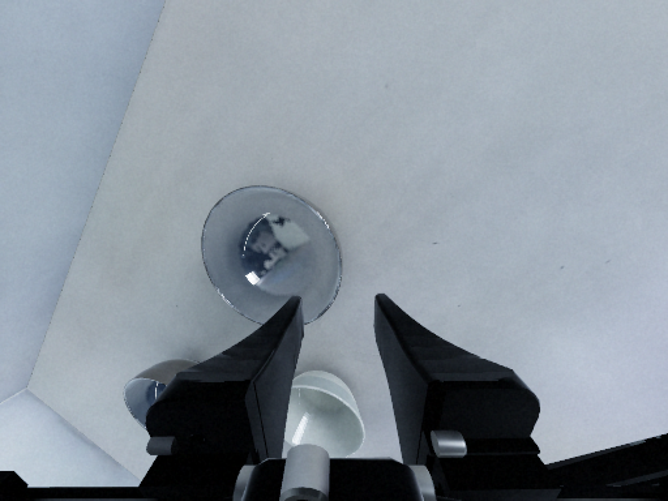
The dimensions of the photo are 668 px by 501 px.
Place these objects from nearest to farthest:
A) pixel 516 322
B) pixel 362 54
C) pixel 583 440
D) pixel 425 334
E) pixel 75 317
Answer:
pixel 425 334 → pixel 362 54 → pixel 516 322 → pixel 583 440 → pixel 75 317

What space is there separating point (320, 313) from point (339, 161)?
0.156 m

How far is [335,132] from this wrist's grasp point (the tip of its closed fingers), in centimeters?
17.8

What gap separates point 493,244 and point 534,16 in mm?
181

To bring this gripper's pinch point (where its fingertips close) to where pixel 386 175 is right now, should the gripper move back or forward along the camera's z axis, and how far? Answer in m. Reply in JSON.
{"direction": "forward", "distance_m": 0.093}

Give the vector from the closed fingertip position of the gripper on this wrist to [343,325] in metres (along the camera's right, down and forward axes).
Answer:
(0.011, 0.067, 0.160)

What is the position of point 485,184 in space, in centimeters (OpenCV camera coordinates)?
(14.4, -6.3, 19.8)

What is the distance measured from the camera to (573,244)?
199mm

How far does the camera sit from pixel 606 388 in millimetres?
234

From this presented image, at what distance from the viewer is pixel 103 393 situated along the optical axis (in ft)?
1.541

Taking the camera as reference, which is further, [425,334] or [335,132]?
[335,132]

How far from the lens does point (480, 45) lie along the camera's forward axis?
6.68 inches

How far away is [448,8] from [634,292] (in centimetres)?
30.8

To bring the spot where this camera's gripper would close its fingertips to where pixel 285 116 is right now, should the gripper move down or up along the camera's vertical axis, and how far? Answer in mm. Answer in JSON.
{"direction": "up", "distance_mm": 172}

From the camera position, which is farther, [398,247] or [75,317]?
[75,317]

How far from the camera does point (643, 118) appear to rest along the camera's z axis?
0.163 m

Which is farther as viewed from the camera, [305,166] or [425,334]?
[305,166]

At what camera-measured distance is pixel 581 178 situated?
182 mm

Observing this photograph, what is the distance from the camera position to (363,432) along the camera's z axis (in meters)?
0.260

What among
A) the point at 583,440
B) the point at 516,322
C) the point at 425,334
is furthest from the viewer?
the point at 583,440

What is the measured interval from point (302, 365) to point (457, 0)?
1.410 ft

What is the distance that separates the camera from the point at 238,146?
9.28 inches

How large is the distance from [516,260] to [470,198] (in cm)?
8.0

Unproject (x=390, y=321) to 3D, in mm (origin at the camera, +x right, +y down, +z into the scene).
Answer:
(23, 28, 83)

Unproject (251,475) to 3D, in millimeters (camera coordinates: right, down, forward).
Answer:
(-10, 28, 26)

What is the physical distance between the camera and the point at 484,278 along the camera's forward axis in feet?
0.738

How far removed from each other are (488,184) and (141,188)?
413 millimetres
